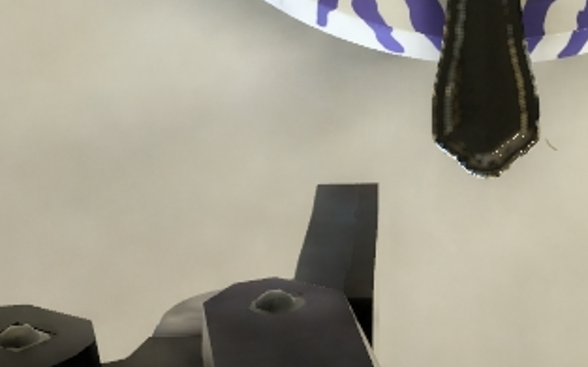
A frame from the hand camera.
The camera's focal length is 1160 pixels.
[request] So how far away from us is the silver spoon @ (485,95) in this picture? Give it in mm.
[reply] 199 mm.
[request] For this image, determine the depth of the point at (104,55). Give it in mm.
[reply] 255 mm.
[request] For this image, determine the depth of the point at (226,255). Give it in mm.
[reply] 244 mm.
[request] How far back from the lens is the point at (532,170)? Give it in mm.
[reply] 241 mm.
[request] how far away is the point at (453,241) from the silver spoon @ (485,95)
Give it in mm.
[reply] 50 mm.
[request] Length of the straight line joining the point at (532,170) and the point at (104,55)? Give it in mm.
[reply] 95 mm.
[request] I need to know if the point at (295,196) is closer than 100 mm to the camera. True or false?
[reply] False.
